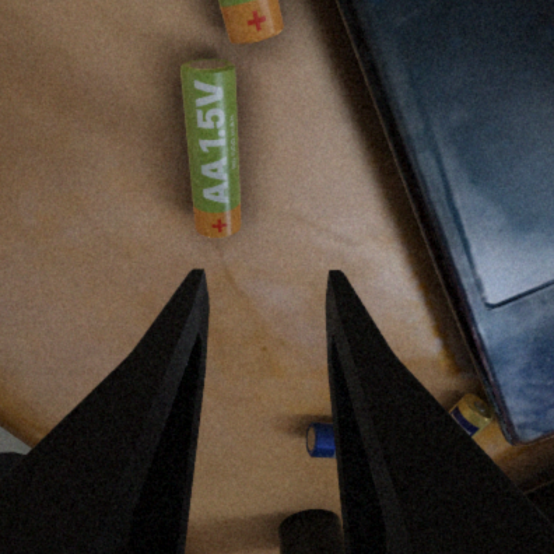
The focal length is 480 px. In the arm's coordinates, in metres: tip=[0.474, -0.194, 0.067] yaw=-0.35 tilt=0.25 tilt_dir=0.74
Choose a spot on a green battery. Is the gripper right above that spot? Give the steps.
Green battery: pixel (206, 77)
Where the gripper would land: (254, 203)
Error right in the image ≈ -0.012 m
Error up in the image ≈ 0.044 m
Image right, in the arm's axes = (cos(yaw), sin(yaw)) = (cos(-0.35), sin(-0.35)) = (0.939, -0.343)
Image up, in the arm's axes = (-sin(yaw), cos(yaw)) = (0.343, 0.939)
Move = error right × image right + error up × image up = -0.012 × (0.939, -0.343) + 0.044 × (0.343, 0.939) = (0.004, 0.045) m
New position = tip + move = (0.474, -0.194) + (0.004, 0.045) = (0.478, -0.149) m
Distance to move = √(0.004² + 0.045²) = 0.045 m
Lined up (within 0.02 m)? 0.045 ≥ 0.02, so no
